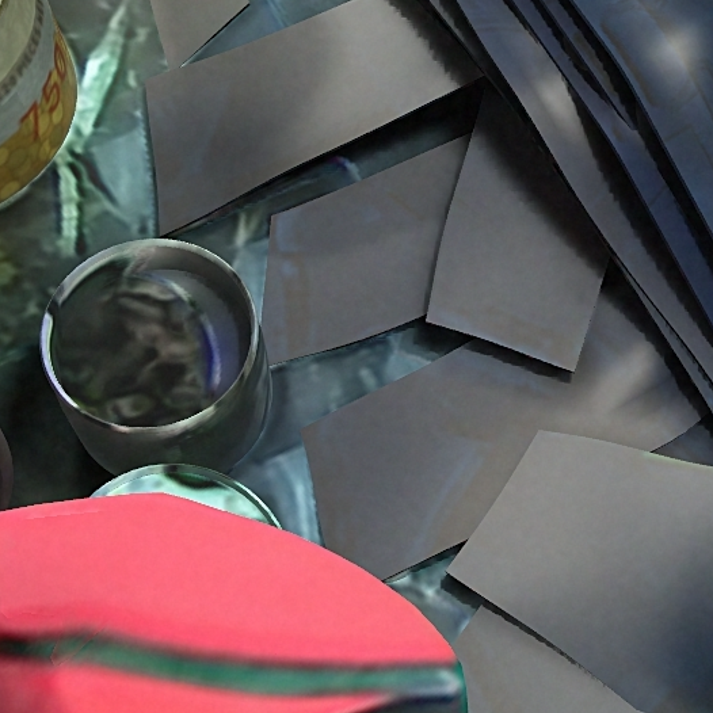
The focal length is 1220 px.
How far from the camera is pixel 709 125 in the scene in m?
0.48

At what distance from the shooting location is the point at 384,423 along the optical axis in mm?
525

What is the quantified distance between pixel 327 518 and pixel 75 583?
0.14 meters

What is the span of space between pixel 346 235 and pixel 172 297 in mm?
98

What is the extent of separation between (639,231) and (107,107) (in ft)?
0.88

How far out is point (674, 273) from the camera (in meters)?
0.51

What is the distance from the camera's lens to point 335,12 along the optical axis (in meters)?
0.59

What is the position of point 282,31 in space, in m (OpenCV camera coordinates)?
(-0.036, -0.159, 0.595)

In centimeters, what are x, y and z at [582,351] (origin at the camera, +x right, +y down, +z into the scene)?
(9.7, -0.2, 52.2)

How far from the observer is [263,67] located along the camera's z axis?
58.8 cm

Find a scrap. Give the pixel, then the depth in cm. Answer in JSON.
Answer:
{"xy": [206, 14], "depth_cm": 62.2}

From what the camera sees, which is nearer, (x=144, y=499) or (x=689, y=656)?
(x=144, y=499)

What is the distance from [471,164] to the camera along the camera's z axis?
0.55 metres

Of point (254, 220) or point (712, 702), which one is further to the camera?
point (254, 220)

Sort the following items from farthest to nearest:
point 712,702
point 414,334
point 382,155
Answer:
point 382,155
point 414,334
point 712,702

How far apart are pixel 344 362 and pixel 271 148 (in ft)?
0.35

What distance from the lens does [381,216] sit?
56.8cm

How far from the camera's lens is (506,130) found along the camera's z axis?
555 millimetres
